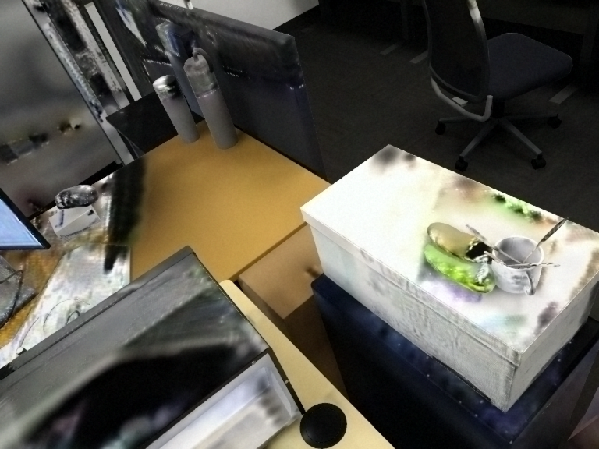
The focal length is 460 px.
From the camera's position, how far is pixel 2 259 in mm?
1451

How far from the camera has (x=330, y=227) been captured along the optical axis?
38.10 inches

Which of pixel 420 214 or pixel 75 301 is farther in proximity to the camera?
pixel 75 301

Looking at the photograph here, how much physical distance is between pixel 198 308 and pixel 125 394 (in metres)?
0.17

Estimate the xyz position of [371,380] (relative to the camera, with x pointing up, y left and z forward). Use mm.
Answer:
(-423, -196, 1259)

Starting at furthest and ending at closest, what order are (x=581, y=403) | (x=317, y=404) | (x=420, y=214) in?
(x=581, y=403) > (x=420, y=214) > (x=317, y=404)

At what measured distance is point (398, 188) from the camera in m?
1.01

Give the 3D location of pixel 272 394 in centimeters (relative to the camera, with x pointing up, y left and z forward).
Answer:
(-26.1, 4.1, 70.8)

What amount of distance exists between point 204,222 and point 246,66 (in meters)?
0.55

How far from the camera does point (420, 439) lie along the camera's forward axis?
1230 mm

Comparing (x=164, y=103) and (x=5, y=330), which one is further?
(x=164, y=103)

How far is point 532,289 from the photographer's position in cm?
70.1

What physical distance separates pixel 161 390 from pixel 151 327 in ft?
0.40

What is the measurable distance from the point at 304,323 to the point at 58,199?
92.6 centimetres

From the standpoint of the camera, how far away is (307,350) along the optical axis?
1323 millimetres

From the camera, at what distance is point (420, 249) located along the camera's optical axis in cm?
87.2

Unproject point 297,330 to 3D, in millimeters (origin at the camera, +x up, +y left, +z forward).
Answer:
(-287, 5, 1246)

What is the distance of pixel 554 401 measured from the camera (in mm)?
917

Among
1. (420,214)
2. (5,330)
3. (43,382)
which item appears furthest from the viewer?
(5,330)

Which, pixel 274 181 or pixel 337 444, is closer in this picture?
pixel 337 444

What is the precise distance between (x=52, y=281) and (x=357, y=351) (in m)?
0.97

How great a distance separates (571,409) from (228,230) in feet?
3.43

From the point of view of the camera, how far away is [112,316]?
2.618ft
